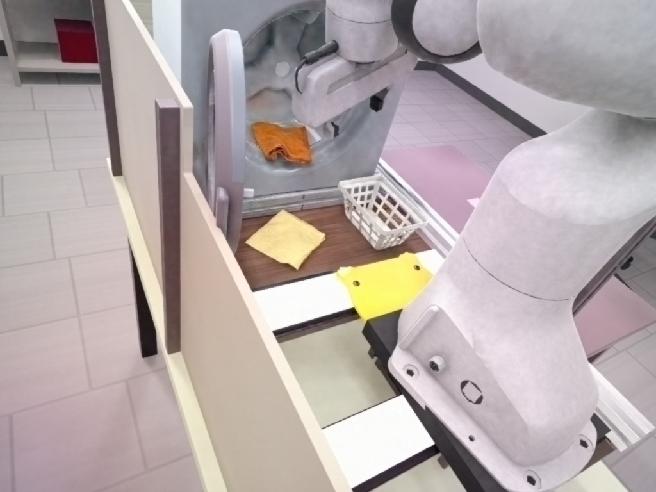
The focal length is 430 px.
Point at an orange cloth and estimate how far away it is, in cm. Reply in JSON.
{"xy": [268, 132], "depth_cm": 74.8}
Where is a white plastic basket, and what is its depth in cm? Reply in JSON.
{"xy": [377, 226], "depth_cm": 71.8}
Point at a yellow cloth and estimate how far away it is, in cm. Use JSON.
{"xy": [276, 239], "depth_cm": 72.0}
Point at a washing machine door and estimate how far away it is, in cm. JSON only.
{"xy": [222, 98], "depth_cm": 38.3}
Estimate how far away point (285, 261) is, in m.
0.689
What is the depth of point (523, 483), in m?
0.367
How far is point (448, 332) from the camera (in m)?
0.391
